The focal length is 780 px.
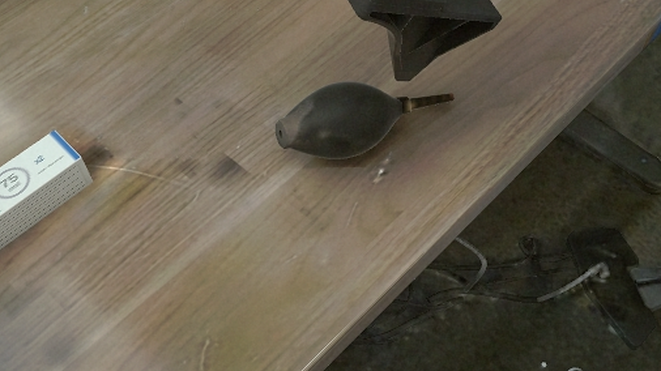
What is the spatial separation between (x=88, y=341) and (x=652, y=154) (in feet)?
4.62

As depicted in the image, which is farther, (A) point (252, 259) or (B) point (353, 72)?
(B) point (353, 72)

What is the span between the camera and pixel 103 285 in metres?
0.51

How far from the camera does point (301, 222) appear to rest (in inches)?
20.91

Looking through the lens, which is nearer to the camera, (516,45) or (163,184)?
(163,184)

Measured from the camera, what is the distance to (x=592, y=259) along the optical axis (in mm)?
1463

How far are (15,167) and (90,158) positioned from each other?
5.6 centimetres

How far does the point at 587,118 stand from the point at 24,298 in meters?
1.38

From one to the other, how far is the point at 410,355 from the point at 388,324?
0.07 m

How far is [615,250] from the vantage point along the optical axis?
4.831 ft

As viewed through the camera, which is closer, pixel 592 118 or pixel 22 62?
pixel 22 62

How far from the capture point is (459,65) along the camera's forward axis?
610 mm

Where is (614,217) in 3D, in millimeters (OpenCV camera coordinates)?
(557, 63, 1537)

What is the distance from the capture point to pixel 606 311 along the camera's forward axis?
140.1 centimetres

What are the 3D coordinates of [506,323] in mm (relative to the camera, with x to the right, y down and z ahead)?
(317, 249, 1416)

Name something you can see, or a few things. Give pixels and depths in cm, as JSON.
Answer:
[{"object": "toothpaste box", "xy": [51, 183], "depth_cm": 52.6}, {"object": "black air blower", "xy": [357, 106], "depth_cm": 52.3}]

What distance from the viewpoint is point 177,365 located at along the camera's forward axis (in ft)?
1.56

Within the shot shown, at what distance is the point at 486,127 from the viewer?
573mm
